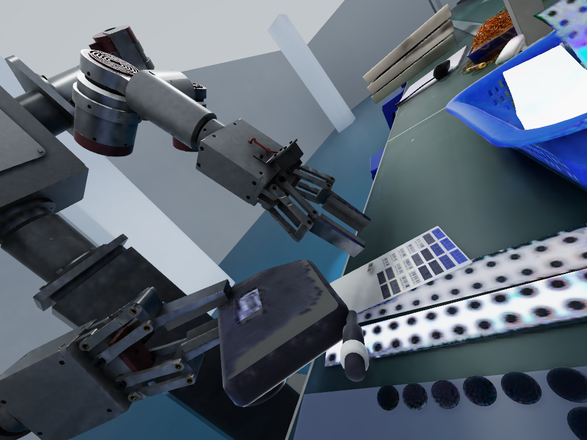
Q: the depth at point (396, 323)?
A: 227 mm
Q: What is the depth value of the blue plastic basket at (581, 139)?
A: 169 mm
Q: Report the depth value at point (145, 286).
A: 495 mm
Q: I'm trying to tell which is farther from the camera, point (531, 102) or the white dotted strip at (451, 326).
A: point (531, 102)
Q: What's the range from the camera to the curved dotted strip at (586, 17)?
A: 279 mm
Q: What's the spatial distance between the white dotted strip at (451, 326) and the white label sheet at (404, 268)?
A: 88 mm
